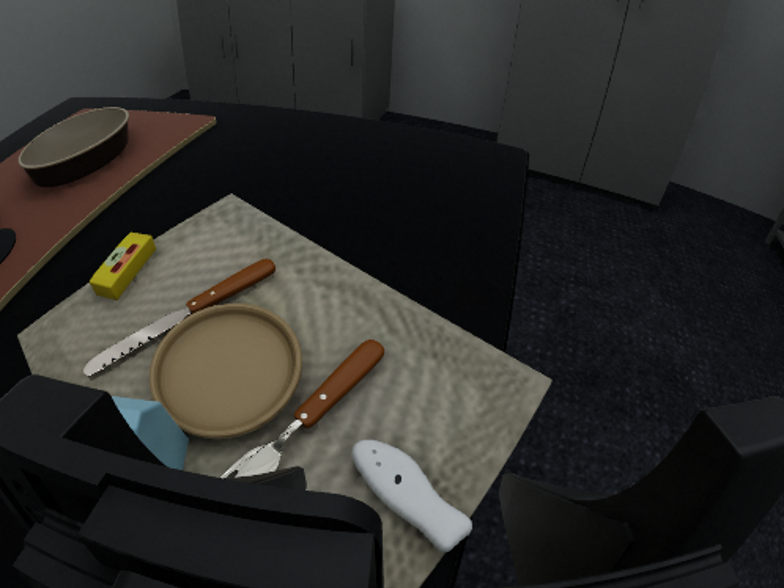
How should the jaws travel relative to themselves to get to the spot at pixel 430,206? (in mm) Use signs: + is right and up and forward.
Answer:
+22, +11, +383
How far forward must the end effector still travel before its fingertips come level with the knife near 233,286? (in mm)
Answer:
223
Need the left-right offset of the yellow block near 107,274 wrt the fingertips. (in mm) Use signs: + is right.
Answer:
-294
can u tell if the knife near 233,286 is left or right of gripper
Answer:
left
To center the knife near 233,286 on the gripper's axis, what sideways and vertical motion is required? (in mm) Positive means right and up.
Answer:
-159, -24
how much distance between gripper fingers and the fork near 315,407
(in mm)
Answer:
154
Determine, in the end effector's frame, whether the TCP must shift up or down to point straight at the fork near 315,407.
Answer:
down
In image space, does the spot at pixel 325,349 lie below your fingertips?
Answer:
no
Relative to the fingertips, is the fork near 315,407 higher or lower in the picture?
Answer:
higher
